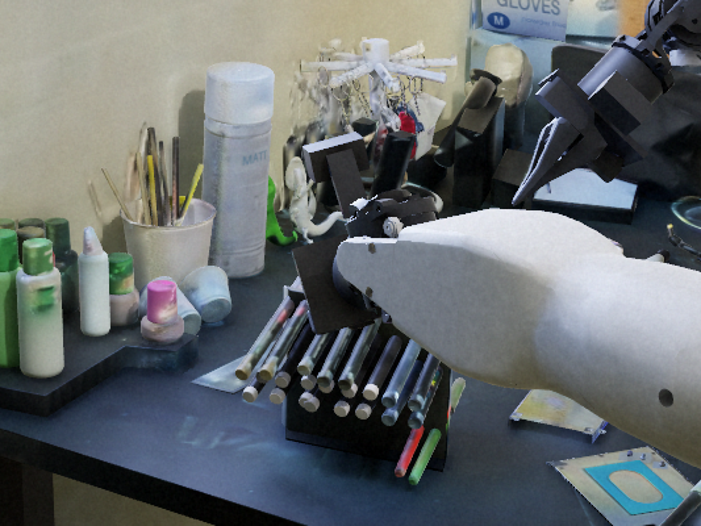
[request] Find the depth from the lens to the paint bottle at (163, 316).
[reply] 1.56 meters.
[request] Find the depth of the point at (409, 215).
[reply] 1.16 meters.
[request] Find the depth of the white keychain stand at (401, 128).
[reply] 1.94 meters.
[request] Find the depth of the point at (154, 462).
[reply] 1.40 meters.
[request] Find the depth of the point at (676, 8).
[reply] 1.47 meters.
